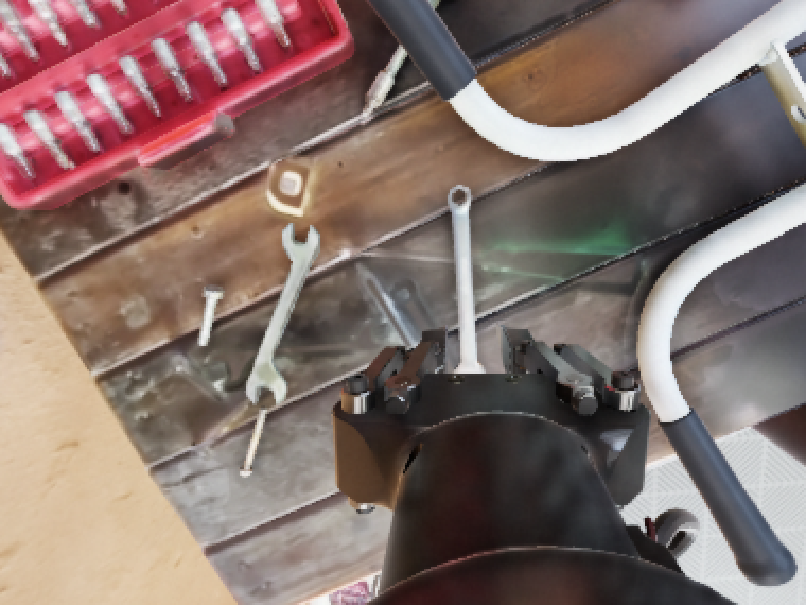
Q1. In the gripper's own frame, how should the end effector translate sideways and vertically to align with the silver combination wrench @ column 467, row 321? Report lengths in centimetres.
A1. left: 0.1 centimetres / down: 1.1 centimetres

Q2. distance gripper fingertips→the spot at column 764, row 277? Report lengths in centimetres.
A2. 21.7 centimetres

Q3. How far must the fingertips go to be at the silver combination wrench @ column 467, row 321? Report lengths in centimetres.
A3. 5.3 centimetres

